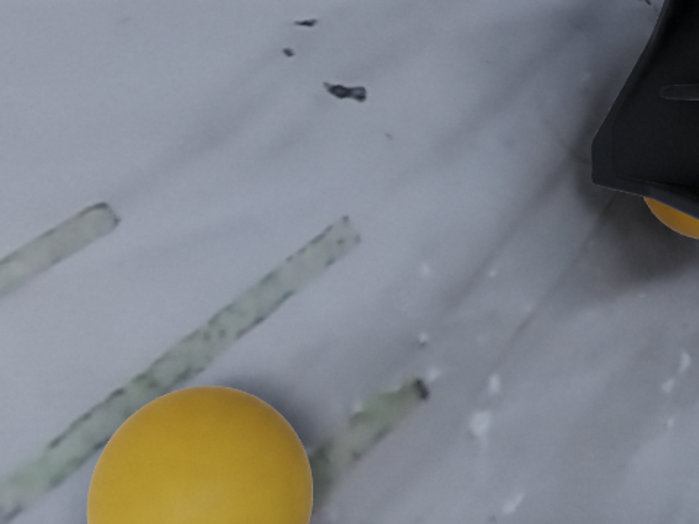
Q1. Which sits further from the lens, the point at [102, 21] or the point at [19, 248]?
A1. the point at [102, 21]

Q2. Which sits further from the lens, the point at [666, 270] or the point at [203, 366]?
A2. the point at [666, 270]

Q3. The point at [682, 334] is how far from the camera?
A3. around 7.1 inches

